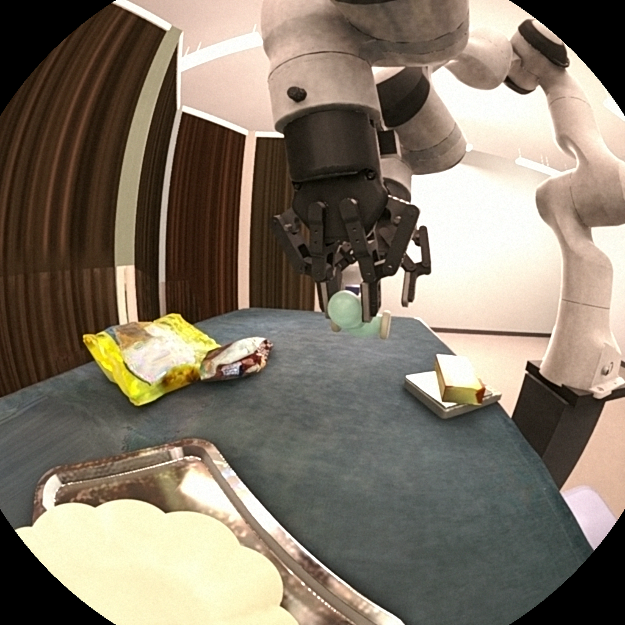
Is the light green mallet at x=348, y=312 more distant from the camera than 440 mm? Nope.
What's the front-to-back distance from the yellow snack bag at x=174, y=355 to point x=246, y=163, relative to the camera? Roughly 974 mm farther from the camera.
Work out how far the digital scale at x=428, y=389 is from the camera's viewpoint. Its depth is about 308 mm.
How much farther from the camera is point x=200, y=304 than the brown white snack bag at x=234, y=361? It's 852 mm deeper.
